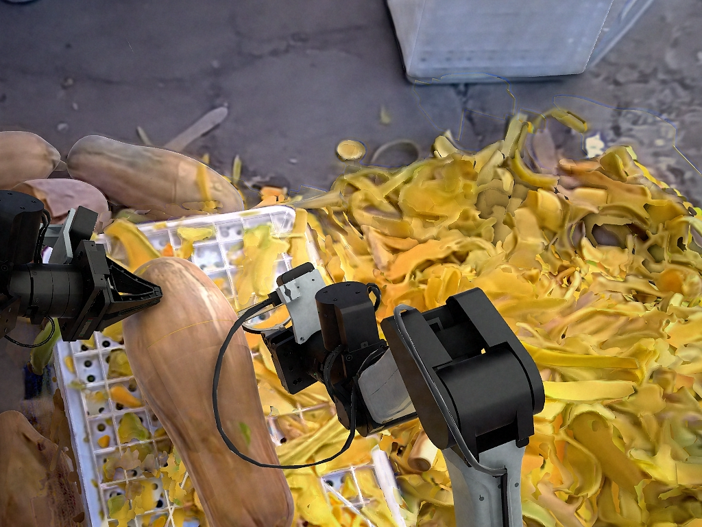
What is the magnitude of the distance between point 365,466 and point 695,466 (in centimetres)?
51.0

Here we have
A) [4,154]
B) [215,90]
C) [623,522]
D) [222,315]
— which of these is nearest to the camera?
[222,315]

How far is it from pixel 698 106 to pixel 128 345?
4.326 feet

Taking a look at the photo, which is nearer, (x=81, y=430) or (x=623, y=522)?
(x=81, y=430)

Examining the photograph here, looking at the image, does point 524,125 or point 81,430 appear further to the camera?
point 524,125

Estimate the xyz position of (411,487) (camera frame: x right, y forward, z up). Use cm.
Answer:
(7.2, 140.9, -26.6)

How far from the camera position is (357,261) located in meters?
1.827

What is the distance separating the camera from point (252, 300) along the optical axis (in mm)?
1498

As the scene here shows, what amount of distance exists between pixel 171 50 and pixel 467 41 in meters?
0.514

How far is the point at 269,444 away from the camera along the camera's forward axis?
1297 mm

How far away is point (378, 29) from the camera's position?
2158 mm

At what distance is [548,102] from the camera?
2.147 meters

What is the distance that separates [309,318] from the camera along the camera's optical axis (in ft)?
4.348

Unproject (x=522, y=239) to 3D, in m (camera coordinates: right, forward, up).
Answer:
(0.281, 1.940, 0.040)

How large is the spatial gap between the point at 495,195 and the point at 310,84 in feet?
1.250

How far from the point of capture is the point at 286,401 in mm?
1415

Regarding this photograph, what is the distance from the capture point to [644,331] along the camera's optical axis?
1.700 meters
